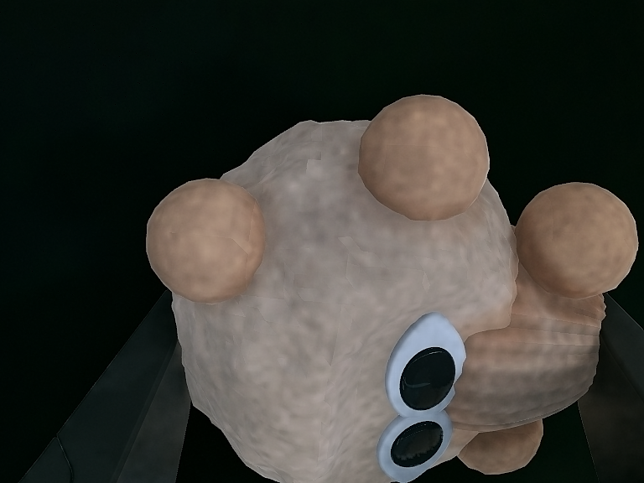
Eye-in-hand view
<question>is the point at (191, 447) more distant from the lens than the plush keychain at pixel (378, 307)
Return a boolean.</question>
<answer>true</answer>
<question>Is the camera more than 31 cm away from the point at (394, 38)? Return a boolean.</question>
<answer>false</answer>
<question>Please tell me the depth of the point at (589, 326) as seen from the camera. I need it in centimeters.</question>
<answer>11.4 cm</answer>
<question>So how far away from us is the point at (266, 458) in this picture (centimeters)?</question>
<answer>10.8 cm</answer>
<question>What's the z-distance of the point at (122, 422) from the camera (centimeters)?</question>
<answer>9.9 cm</answer>
<question>What depth does the camera see the point at (265, 421) at (centimeters)?</question>
<answer>10.3 cm</answer>
<question>Can you estimate how far the plush keychain at pixel (378, 307) is from the point at (122, 422) (centimeters)?</question>
<answer>3.8 cm</answer>
